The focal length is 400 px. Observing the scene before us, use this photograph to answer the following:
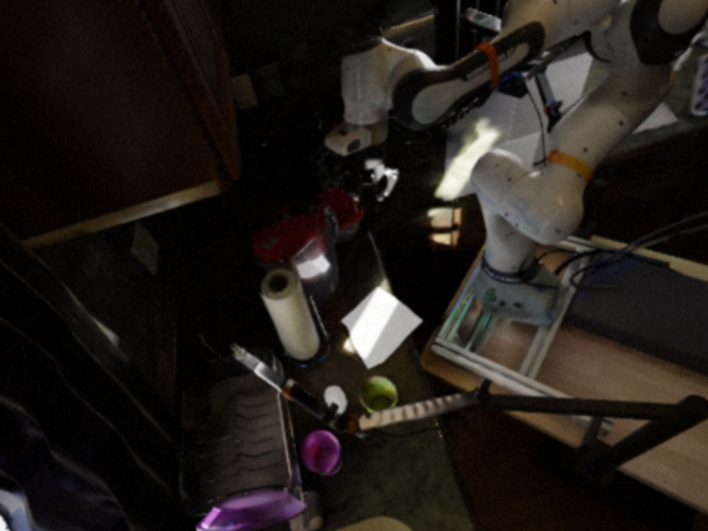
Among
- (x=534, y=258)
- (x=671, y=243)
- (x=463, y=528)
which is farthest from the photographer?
(x=671, y=243)

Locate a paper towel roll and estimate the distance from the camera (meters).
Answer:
(287, 293), 0.780 meters

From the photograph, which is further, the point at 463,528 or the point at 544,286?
the point at 544,286

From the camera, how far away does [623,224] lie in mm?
1619

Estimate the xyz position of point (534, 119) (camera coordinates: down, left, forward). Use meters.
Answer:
(-0.477, -0.584, 1.443)

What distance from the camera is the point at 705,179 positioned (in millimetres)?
1536

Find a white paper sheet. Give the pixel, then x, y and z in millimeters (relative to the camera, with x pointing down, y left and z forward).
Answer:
[377,311], at (124, -55, 1059)

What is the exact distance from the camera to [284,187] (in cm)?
132.7

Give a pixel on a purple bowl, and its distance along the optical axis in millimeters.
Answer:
(271, 502), 590 millimeters

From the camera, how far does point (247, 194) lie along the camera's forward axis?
144.0 centimetres

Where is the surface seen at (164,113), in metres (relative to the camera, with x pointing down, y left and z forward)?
(-0.209, 0.265, 0.546)

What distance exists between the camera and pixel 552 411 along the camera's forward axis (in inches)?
23.60

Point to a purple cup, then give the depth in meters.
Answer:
(321,448), 0.857 meters

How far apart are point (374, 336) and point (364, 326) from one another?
4.1 cm

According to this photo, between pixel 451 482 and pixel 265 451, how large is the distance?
1.281 ft

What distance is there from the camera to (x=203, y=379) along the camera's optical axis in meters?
0.937

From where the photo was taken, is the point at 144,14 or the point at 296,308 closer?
the point at 144,14

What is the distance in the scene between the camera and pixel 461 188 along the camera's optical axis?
1295 mm

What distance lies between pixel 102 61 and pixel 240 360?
1.541ft

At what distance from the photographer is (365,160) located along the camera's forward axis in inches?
34.17

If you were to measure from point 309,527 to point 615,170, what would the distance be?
1.373 metres
